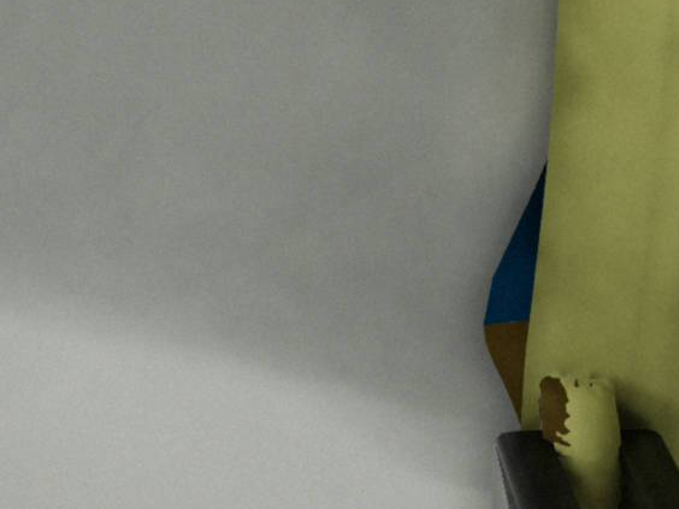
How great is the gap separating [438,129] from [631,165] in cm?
2.7

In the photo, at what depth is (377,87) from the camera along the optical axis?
0.540 ft

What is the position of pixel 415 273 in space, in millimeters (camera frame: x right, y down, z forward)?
(11, 3, 171)

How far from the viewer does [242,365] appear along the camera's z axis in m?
0.17

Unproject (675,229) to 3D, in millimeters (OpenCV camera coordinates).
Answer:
(45, -3, 158)

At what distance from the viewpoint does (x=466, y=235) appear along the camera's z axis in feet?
0.56

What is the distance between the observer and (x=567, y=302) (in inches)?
6.36

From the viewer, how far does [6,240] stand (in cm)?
17.1

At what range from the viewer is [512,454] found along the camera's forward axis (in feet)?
0.51

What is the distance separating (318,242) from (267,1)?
1.34 inches

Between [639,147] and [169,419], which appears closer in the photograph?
[639,147]

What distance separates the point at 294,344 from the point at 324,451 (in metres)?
0.02

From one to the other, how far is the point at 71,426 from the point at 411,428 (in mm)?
51

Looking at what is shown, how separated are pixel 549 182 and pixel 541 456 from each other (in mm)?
36

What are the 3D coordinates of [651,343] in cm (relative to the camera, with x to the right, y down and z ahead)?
(4.2, 1.2, 16.2)

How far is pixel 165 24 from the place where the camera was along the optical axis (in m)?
0.16

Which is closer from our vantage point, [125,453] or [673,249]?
[673,249]

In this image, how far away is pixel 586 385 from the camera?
0.16m

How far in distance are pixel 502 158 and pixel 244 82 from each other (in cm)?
3.7

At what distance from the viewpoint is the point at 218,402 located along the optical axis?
0.18 meters
